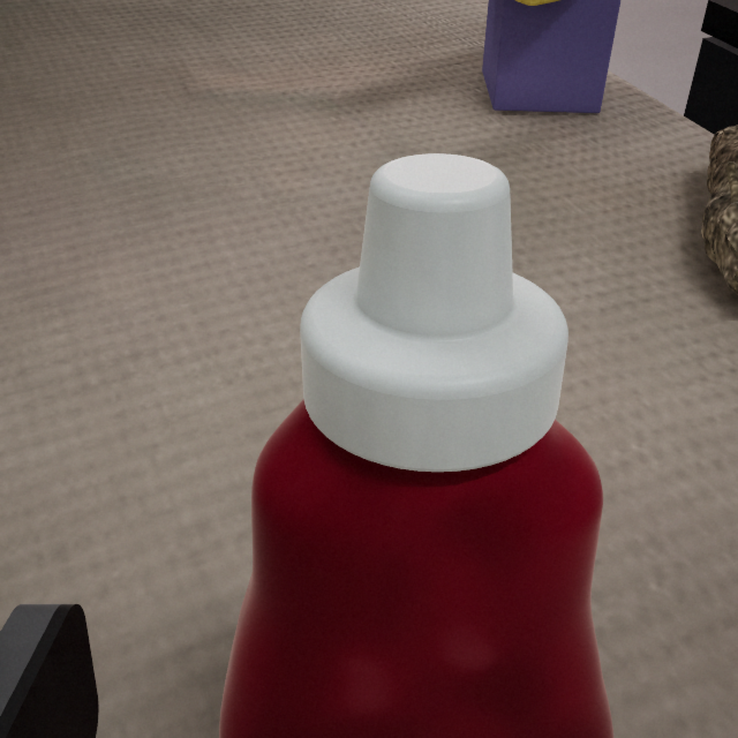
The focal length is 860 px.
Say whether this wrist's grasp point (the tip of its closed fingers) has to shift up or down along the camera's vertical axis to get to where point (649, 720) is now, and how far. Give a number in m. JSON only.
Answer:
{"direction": "down", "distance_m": 0.064}

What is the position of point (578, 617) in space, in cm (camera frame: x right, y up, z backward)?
(3.5, -4.1, -14.2)

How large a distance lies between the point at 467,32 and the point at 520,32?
168 mm

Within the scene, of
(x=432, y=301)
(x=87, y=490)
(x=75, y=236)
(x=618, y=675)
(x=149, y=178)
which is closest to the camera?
(x=432, y=301)

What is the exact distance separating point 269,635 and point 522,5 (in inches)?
18.74

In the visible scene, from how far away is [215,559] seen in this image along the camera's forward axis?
283 mm

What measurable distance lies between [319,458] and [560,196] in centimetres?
38.5

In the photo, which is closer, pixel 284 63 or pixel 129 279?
pixel 129 279

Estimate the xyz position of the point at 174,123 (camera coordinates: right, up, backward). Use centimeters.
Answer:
(-12.5, 15.7, -55.0)

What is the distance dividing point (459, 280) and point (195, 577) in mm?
197

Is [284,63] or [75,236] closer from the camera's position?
[75,236]

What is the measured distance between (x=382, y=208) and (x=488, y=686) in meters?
0.081

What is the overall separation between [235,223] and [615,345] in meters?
0.206

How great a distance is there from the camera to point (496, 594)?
0.428 feet

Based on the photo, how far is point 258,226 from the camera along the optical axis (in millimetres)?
451

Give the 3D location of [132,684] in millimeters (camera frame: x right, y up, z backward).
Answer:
(-69, -91, -249)

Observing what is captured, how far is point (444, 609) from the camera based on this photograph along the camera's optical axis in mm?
131

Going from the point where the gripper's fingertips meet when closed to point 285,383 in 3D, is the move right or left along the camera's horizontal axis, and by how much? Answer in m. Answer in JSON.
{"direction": "left", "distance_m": 0.042}

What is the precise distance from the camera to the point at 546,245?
43.8 cm

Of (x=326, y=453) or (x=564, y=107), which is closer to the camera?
(x=326, y=453)

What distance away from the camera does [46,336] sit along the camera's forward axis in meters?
0.377

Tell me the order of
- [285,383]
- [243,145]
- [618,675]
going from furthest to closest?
1. [243,145]
2. [285,383]
3. [618,675]

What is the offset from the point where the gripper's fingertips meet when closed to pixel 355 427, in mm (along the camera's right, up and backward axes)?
(-9, 27, -2)

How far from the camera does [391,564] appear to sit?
0.127 meters

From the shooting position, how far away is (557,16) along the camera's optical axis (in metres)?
0.525

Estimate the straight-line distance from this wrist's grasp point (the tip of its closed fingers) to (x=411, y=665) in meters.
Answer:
0.027

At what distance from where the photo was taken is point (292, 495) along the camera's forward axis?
5.09 inches
